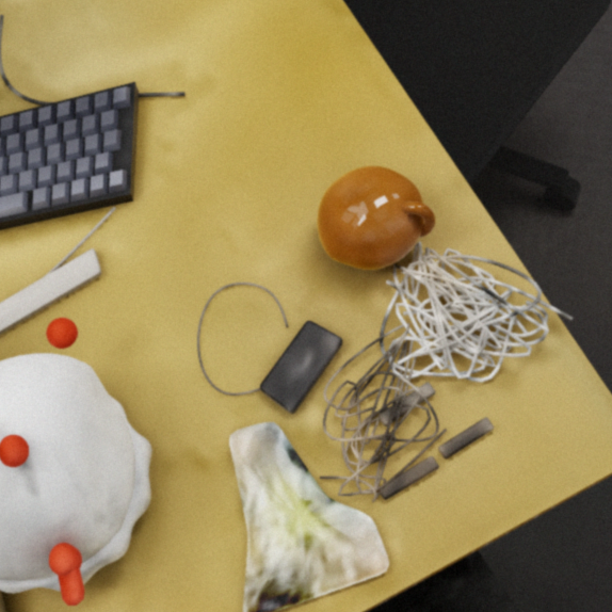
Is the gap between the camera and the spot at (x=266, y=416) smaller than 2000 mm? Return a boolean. True
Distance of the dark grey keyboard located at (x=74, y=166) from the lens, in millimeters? About 1172 mm
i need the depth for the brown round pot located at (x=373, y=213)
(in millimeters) About 1060 mm
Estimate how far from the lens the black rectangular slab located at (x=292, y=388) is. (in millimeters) About 1076 mm
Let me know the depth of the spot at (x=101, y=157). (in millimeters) About 1166 mm
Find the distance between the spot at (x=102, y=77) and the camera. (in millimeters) About 1235 mm
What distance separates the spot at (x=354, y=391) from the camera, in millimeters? About 1073 mm
